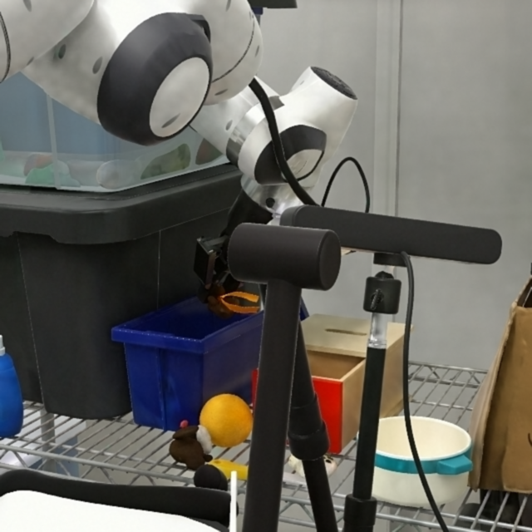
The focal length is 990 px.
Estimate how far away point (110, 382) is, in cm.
129.5
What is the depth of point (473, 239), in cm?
76.1
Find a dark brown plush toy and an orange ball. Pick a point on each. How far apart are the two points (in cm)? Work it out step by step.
Dark brown plush toy: pixel (182, 447), depth ≈ 116.0 cm
Orange ball: pixel (225, 418), depth ≈ 119.0 cm
Difference across the image ≈ 5.8 cm
Depth difference = 119.0 - 116.0 = 3.0 cm
Distance = √(difference across the image² + depth difference²) = √(5.8² + 3.0²) = 6.5 cm
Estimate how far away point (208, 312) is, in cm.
144.8
